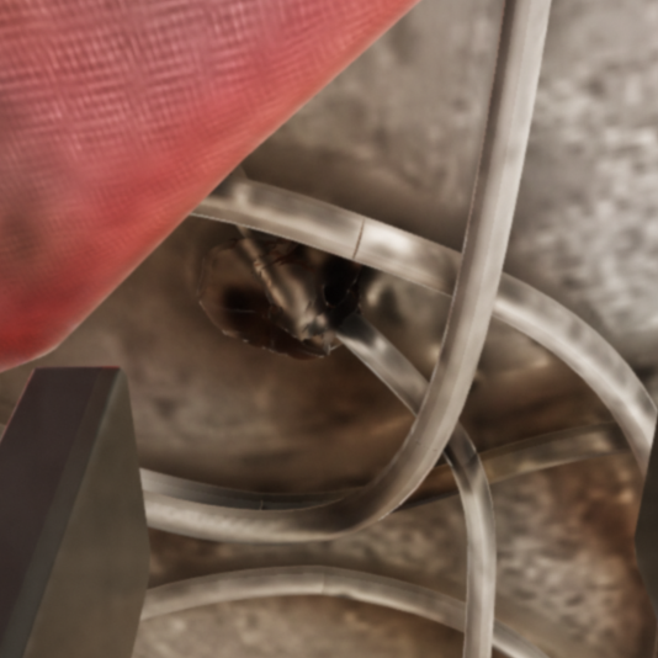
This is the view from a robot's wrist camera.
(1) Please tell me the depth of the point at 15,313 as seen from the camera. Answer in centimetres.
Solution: 10.8 centimetres.
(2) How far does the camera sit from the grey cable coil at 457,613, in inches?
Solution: 8.7 inches.
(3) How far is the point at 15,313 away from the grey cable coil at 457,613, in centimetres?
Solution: 14.3 centimetres.
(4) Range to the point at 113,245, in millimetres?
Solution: 105 millimetres.
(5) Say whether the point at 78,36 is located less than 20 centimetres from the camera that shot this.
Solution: Yes.
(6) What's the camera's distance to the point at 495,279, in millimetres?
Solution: 157 millimetres.
